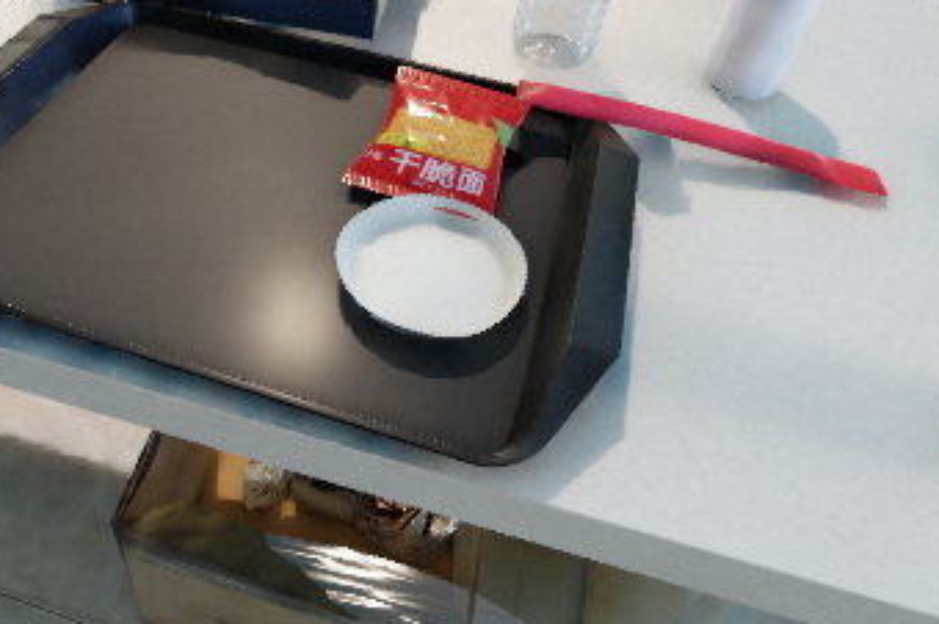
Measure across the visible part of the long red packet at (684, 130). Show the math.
Physical size ≈ 25.4 cm
Edge pixels: (516, 86), (883, 182)
Apparent size = √((883 - 516)² + (182 - 86)²) = 379 px
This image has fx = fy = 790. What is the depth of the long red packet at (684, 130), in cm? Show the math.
Depth = focal length · physical size / apparent size = 790 · 25.4 / 379 = 52.9 cm
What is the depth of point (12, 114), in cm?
51.4
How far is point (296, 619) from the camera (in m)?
0.906
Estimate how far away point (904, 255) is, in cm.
48.6
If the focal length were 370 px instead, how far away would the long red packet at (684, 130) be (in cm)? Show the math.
Depth = focal length · physical size / apparent size = 370 · 25.4 / 379 = 24.8 cm
